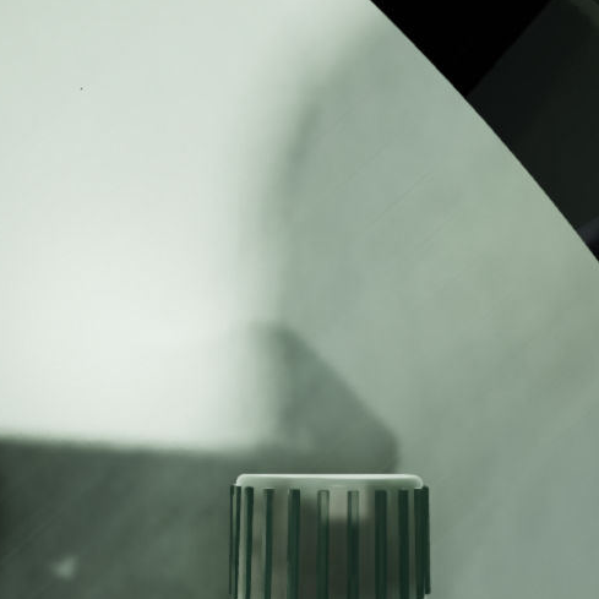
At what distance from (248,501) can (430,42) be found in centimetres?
31.9

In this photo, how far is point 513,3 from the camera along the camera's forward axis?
1.036 ft

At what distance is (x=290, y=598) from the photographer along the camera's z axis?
0.308 feet

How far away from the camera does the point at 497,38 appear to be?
1.104 feet

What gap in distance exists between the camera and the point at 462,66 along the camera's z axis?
36.6 cm

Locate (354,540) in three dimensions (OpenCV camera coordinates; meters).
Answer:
(0.008, 0.033, 0.095)

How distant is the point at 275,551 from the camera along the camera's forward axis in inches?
3.82

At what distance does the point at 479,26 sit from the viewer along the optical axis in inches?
13.32

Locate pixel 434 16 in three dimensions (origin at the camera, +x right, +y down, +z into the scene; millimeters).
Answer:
(66, -137, 353)

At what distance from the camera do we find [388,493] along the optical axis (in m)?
0.099

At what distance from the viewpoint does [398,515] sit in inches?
3.91

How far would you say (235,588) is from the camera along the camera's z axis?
0.336 ft

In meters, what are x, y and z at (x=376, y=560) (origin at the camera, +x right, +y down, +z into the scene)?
(0.011, 0.036, 0.096)
